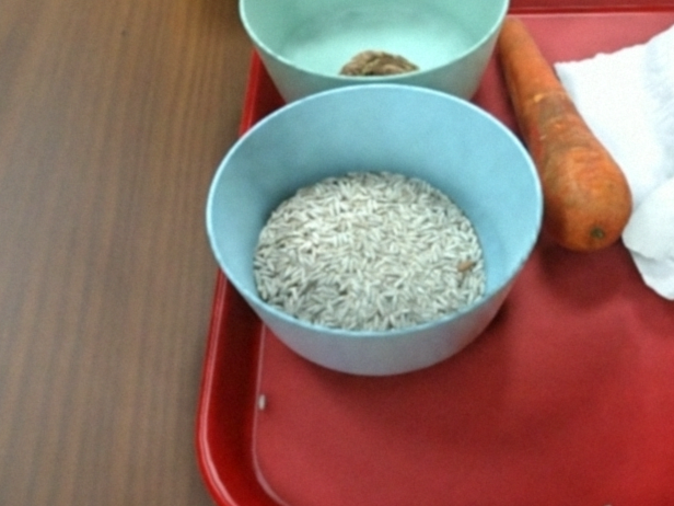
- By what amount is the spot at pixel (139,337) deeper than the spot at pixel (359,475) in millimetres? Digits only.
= 50
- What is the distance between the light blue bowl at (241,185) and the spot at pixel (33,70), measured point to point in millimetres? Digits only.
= 179
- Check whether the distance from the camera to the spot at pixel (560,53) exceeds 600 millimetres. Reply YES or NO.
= NO.
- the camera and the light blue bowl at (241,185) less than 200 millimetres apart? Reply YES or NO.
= NO.
